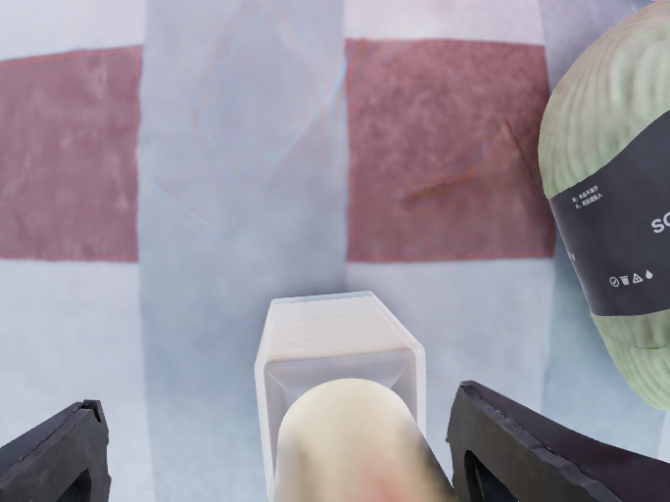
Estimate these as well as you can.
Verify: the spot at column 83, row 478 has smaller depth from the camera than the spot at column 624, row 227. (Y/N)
Y.
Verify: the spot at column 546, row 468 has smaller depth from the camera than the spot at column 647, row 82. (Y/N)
Y.
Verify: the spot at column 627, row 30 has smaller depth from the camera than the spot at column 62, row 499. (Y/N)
N.
